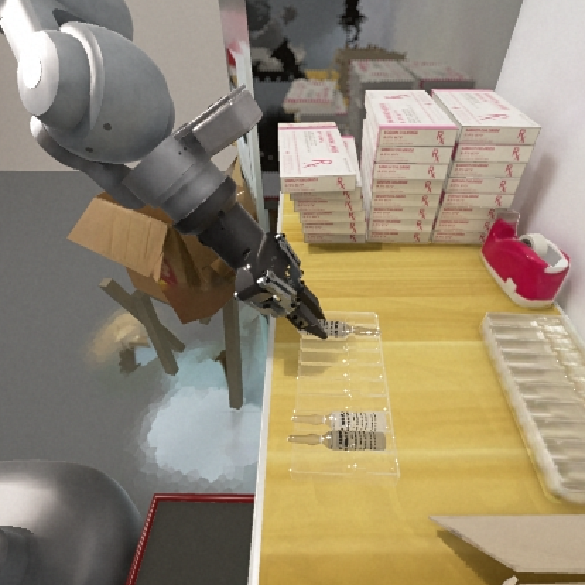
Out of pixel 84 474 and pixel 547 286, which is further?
pixel 84 474

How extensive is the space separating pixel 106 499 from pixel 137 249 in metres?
0.540

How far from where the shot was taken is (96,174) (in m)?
0.302

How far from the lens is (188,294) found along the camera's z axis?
856 millimetres

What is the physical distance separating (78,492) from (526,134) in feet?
3.479

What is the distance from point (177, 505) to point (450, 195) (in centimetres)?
81.5

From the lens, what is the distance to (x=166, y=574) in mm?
695

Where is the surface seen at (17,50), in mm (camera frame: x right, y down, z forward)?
(-193, -172, 247)

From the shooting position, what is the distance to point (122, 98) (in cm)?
24.1

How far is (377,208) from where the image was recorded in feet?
1.816

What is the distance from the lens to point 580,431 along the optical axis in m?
0.328

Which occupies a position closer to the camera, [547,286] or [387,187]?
[547,286]

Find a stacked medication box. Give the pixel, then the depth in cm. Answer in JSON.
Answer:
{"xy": [426, 123], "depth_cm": 47.7}

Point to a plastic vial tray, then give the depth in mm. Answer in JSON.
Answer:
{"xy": [546, 389], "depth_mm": 360}

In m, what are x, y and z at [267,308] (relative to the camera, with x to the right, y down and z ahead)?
(-0.024, 0.014, 0.348)

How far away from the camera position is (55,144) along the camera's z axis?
0.906ft

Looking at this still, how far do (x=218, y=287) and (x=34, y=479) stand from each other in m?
0.572

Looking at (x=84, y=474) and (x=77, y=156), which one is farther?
(x=84, y=474)

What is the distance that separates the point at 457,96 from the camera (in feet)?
1.891
